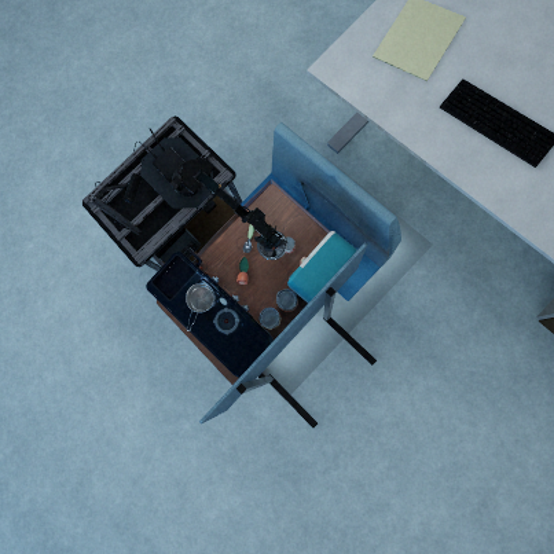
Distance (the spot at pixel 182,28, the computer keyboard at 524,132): 6 feet
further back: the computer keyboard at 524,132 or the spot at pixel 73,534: the spot at pixel 73,534
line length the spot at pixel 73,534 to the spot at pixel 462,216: 7 feet
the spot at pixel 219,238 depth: 6 feet
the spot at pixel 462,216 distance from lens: 8 feet
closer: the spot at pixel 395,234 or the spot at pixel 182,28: the spot at pixel 395,234
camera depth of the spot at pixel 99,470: 8 feet
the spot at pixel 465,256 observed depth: 8 feet
